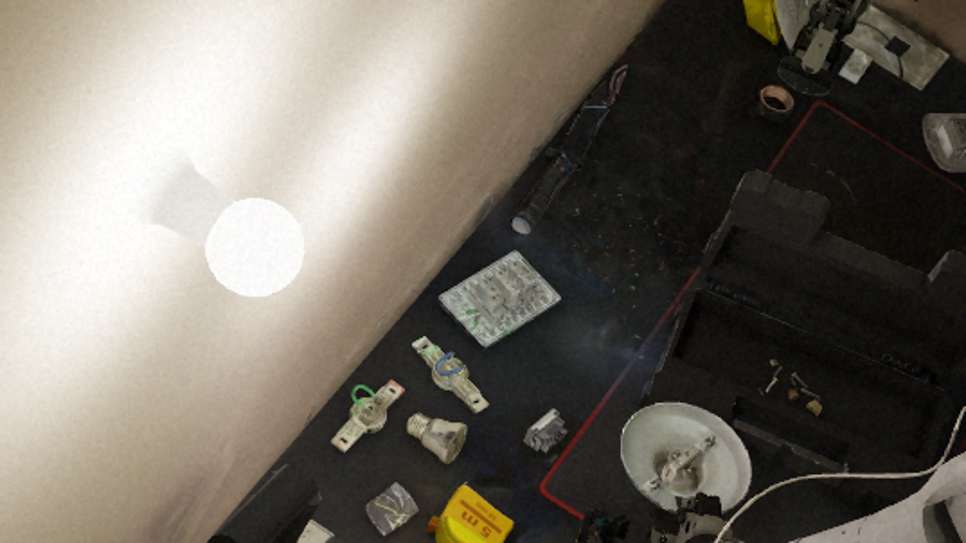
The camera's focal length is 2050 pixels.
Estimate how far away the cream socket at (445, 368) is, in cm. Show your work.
Physical size ≈ 10.4 cm
Edges: (417, 340), (484, 407)
Apparent size = sqrt((484 - 417)^2 + (407 - 340)^2) = 95 px
Depth = focal length * physical size / apparent size = 2050 * 10.4 / 95 = 224.4 cm
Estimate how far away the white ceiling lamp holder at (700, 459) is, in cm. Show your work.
Physical size ≈ 13.9 cm
Edges: (620, 458), (749, 458)
Apparent size = 749 - 620 = 129 px
Depth = focal length * physical size / apparent size = 2050 * 13.9 / 129 = 220.9 cm
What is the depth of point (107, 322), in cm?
133.8
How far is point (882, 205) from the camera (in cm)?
242.7
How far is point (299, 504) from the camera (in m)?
1.74
